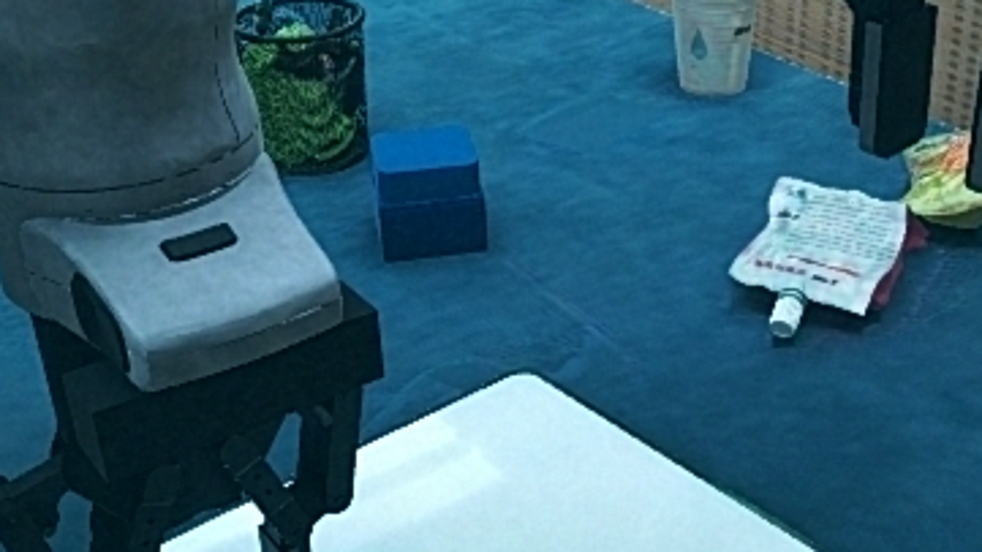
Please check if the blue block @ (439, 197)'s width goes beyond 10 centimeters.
No
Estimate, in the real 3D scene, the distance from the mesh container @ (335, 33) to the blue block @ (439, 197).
About 15.6 centimeters
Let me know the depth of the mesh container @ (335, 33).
About 92.6 centimeters
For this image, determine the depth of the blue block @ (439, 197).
About 84.9 centimeters
